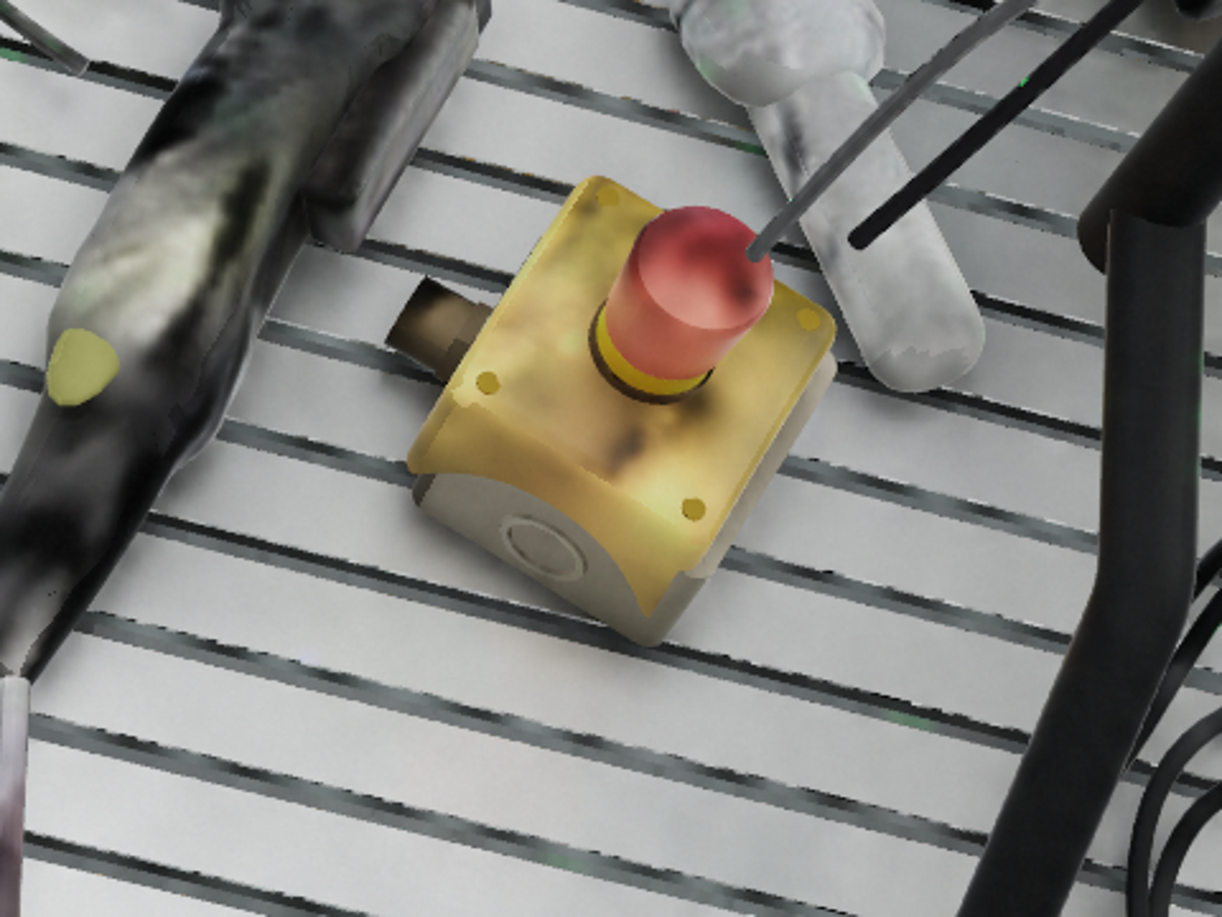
| the emergency stop button depth estimate | 1.3 m |
